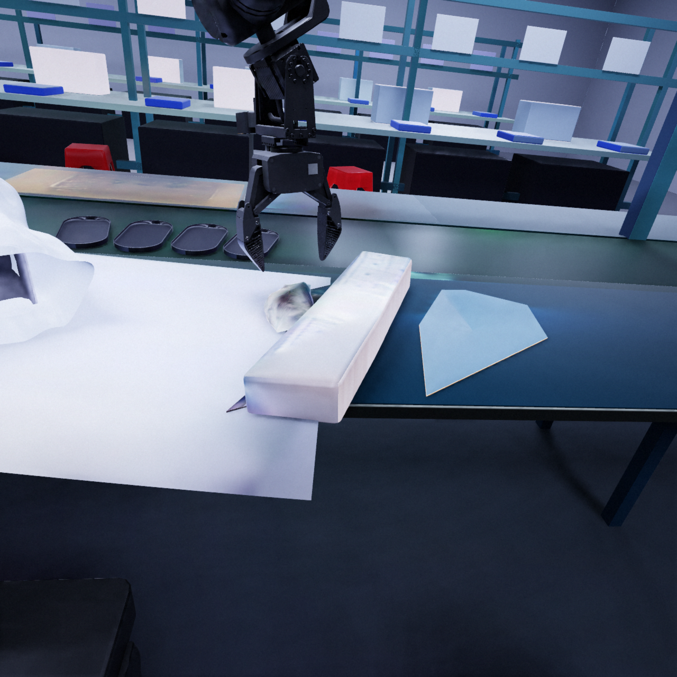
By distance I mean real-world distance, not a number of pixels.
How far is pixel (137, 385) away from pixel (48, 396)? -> ~8.7 centimeters
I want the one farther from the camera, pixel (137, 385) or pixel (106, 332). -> Pixel (106, 332) is more distant.
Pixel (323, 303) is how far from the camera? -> It's about 62.6 centimeters away.
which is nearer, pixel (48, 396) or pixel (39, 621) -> Pixel (48, 396) is closest.
